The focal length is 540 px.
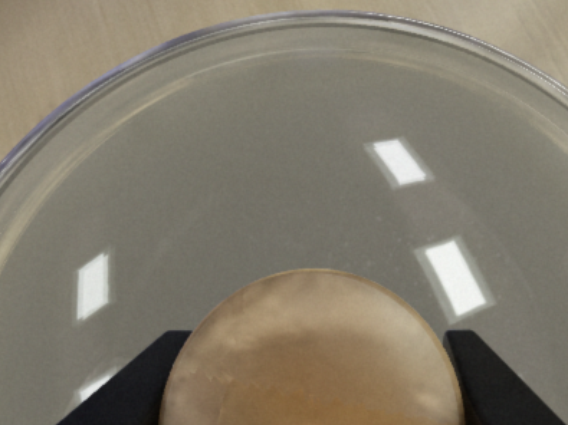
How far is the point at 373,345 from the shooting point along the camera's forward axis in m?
0.06

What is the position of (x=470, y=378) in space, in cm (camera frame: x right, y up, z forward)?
(2.3, -2.0, 6.4)

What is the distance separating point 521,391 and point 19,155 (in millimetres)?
112

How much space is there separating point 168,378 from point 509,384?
40 mm

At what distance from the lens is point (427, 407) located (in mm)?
62

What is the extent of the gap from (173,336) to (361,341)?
0.093ft

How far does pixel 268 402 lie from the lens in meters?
0.06

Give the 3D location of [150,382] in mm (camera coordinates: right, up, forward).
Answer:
(-16, -20, 68)

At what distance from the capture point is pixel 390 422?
2.41 inches

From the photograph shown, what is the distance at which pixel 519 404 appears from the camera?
2.34 inches

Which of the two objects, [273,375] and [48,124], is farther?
[48,124]

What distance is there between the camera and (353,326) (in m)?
0.06

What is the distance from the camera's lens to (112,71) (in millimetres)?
128

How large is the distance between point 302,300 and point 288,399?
11 mm

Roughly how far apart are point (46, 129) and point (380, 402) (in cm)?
10.0

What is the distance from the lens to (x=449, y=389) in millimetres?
62

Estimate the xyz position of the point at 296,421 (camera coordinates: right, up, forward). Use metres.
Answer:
(0.002, -0.023, 0.062)

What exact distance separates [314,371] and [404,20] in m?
0.09

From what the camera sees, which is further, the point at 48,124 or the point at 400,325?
the point at 48,124

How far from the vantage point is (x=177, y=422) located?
64mm

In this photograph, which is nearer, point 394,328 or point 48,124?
point 394,328
